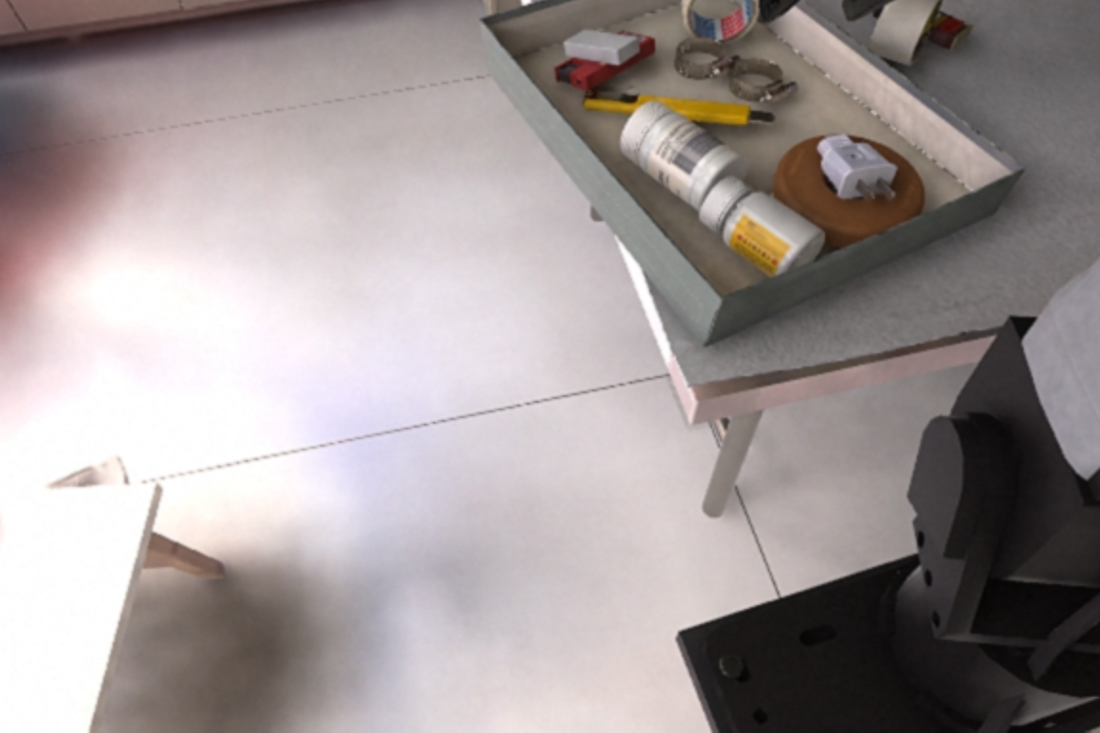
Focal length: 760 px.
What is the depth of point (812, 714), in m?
0.284
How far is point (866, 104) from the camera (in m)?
0.525
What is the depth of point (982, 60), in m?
0.559
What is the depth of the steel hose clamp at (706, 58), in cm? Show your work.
True size ≈ 4.7 cm
Opposite edges: (676, 58), (740, 58)
Size in pixels = 740 − 676 = 64 px
Distance from the camera = focal length × true size / size in pixels = 760 × 4.7 / 64 = 55.8 cm
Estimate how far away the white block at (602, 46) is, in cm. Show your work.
True size ≈ 5.4 cm
Opposite edges: (565, 41), (637, 52)
Size in pixels = √((637 − 565)² + (52 − 41)²) = 73 px
Distance from the camera = focal length × true size / size in pixels = 760 × 5.4 / 73 = 56.2 cm
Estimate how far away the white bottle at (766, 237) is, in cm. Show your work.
True size ≈ 3.7 cm
Opposite edges: (750, 263), (788, 206)
Size in pixels = √((788 − 750)² + (263 − 206)²) = 69 px
Distance from the camera = focal length × true size / size in pixels = 760 × 3.7 / 69 = 40.8 cm
